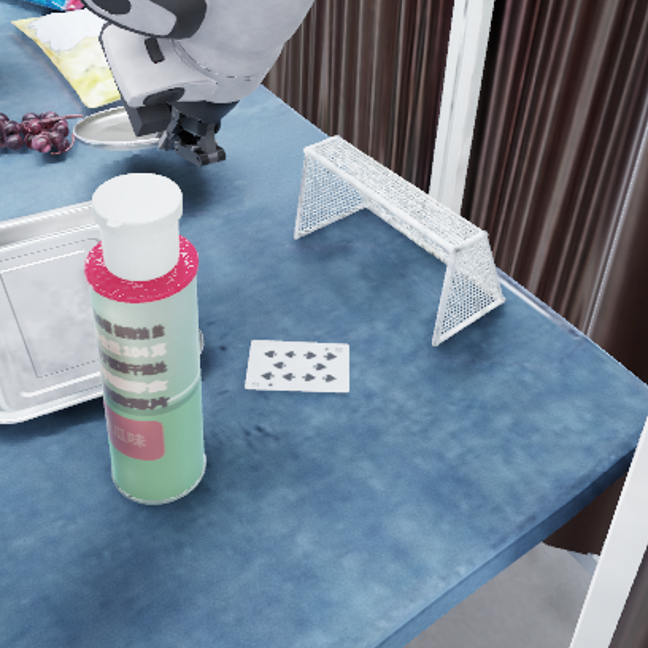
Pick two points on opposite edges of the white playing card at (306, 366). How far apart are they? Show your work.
Actual size ≈ 8.5 cm
Edges: (248, 364), (349, 368)
Size in the image = √((349 − 248)² + (368 − 364)²) = 101 px
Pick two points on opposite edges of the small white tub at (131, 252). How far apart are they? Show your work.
Actual size ≈ 4.6 cm
Edges: (103, 255), (179, 249)
Size in the image = √((179 − 103)² + (255 − 249)²) = 76 px
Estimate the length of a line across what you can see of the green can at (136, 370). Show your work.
Actual size ≈ 6.5 cm
Edges: (100, 372), (199, 368)
Size in the image = √((199 − 100)² + (372 − 368)²) = 99 px
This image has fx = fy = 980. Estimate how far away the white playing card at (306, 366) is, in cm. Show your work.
Distance = focal length × actual size / size in the image = 980 × 8.5 / 101 = 82.5 cm
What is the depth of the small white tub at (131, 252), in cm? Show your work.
Distance = focal length × actual size / size in the image = 980 × 4.6 / 76 = 59.3 cm
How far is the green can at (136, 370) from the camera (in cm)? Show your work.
Distance = focal length × actual size / size in the image = 980 × 6.5 / 99 = 64.3 cm
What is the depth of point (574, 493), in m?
0.746
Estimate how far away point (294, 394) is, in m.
0.802
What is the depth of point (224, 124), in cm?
113.3
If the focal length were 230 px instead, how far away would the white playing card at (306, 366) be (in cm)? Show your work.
Distance = focal length × actual size / size in the image = 230 × 8.5 / 101 = 19.4 cm
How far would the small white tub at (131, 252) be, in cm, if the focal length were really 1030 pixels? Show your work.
Distance = focal length × actual size / size in the image = 1030 × 4.6 / 76 = 62.3 cm
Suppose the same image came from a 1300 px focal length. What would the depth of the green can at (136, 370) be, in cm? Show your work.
Distance = focal length × actual size / size in the image = 1300 × 6.5 / 99 = 85.4 cm
